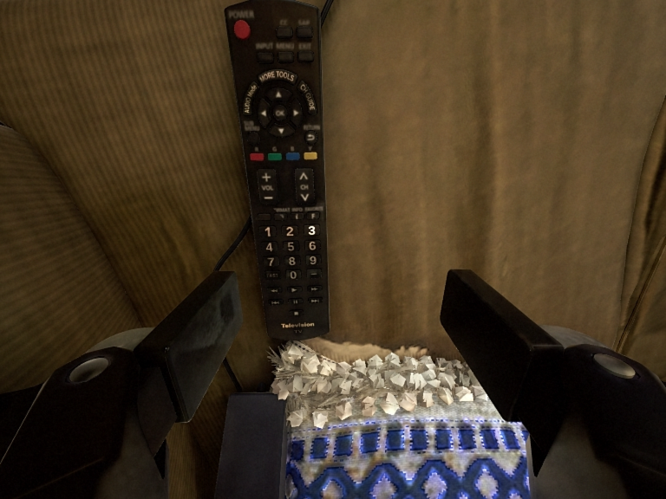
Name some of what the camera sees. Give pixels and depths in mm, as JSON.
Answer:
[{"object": "black remote control", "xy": [275, 32], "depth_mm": 132}, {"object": "dark power adapter", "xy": [264, 464], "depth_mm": 191}]

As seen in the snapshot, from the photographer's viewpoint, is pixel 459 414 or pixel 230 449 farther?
pixel 459 414

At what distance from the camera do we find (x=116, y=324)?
0.154m

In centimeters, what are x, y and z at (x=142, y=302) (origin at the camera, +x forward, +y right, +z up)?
(18.3, -13.9, -3.9)

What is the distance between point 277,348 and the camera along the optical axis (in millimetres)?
219

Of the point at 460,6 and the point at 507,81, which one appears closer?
the point at 460,6

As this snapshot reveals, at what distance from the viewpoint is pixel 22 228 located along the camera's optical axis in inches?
4.29

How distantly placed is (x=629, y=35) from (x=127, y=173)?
42.3 centimetres

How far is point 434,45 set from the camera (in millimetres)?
177

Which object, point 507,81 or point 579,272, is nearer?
point 507,81

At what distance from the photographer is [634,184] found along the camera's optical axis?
0.307 m

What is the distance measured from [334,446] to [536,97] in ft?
1.123

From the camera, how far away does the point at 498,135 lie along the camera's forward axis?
21.5 centimetres

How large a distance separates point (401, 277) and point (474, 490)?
0.176 metres

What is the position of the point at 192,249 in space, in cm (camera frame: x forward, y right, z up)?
(18.0, -10.0, 0.0)

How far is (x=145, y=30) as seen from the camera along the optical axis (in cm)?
14.6

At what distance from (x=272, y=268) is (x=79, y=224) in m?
0.117

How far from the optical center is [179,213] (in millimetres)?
171
